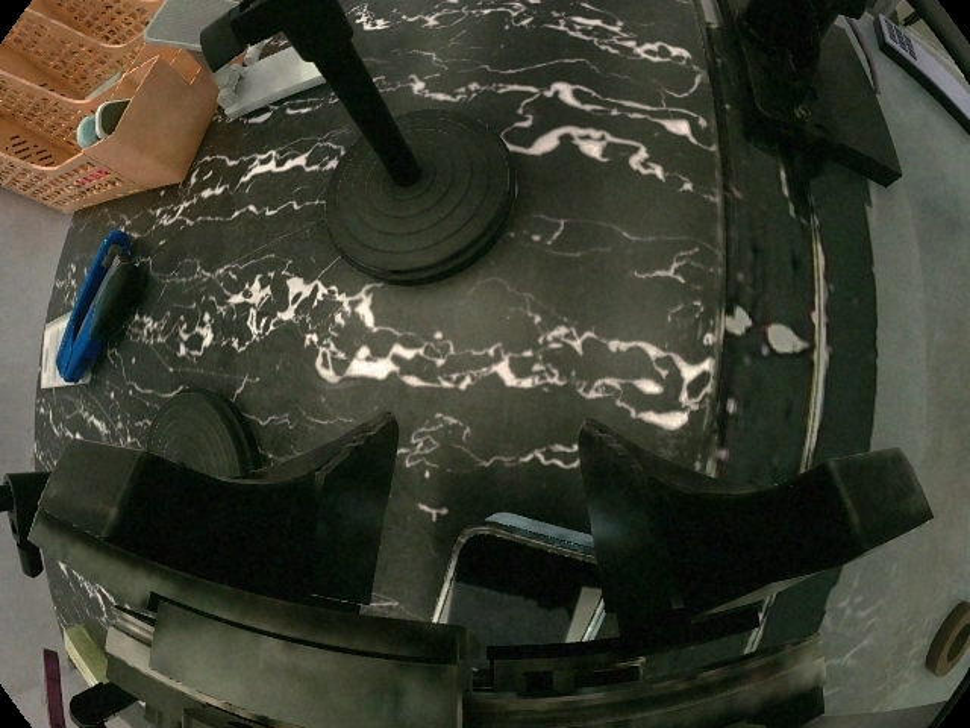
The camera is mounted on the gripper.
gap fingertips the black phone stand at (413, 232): 0.105 meters
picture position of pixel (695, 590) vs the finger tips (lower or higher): lower
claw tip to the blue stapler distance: 0.325 meters
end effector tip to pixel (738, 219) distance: 0.189 meters
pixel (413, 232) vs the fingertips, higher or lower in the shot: higher
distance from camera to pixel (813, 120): 0.162 meters
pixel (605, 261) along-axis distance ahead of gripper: 0.091 meters
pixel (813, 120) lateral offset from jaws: right by 0.210 meters
